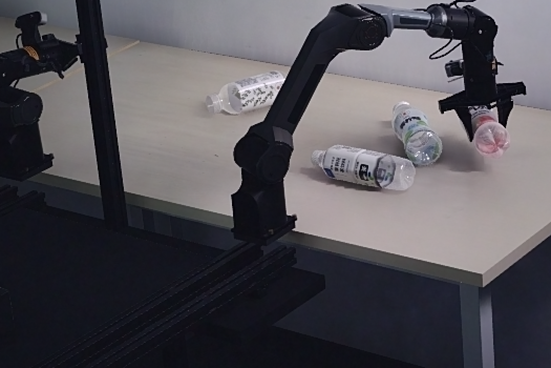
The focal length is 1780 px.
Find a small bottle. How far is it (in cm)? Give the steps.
Pixel: (249, 88)
Edge pixels: (248, 77), (257, 108)
Size in the image = sqrt((257 - 248)**2 + (108 - 77)**2) = 32 px
True size ~ 6.7 cm
Depth = focal length * true size / size in the image = 1780 * 6.7 / 32 = 372.7 cm
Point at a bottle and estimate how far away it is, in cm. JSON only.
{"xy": [422, 150], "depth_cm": 337.2}
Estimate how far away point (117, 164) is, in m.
3.19
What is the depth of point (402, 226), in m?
3.13
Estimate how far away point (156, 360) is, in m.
4.32
